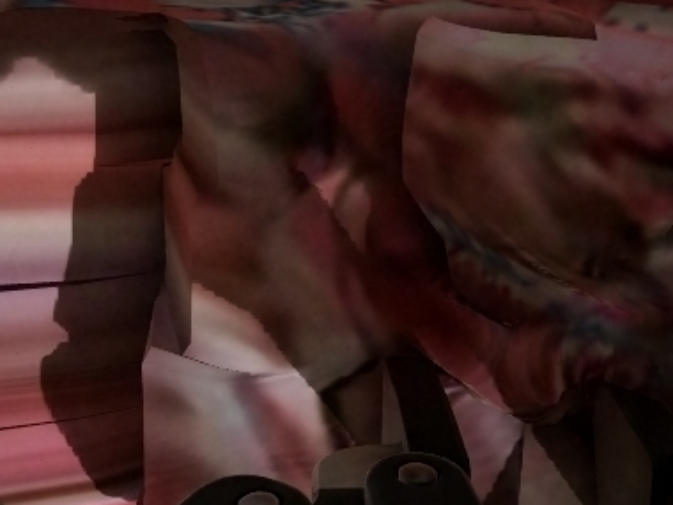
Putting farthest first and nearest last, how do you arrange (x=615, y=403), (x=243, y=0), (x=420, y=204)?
(x=243, y=0) > (x=420, y=204) > (x=615, y=403)

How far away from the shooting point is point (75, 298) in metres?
0.214

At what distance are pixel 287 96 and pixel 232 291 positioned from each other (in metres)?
0.031

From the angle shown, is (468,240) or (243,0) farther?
(243,0)

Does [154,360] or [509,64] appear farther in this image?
[154,360]

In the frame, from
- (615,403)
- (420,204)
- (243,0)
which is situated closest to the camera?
(615,403)

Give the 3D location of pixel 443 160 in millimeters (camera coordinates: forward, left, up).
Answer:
(161, -16, 14)

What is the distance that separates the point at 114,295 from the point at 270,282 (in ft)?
0.199

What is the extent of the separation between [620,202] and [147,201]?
0.325ft

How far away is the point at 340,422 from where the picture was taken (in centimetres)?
17.2

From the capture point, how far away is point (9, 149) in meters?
0.196

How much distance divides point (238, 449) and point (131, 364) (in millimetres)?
55

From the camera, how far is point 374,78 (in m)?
0.179

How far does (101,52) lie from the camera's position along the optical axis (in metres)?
0.193

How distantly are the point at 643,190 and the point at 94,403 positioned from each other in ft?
0.434

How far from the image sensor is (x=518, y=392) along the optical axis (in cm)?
15.5

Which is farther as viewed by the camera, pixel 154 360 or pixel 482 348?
pixel 154 360

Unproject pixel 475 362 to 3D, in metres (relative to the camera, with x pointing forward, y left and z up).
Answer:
(0.159, -0.020, -0.016)

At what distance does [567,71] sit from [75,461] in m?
0.140

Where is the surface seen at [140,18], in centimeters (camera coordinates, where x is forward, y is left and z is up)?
(19.4, 3.5, 4.2)

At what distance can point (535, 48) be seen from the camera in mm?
161

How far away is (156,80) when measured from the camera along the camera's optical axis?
20.2 centimetres

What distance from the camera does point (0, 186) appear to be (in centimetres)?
19.9
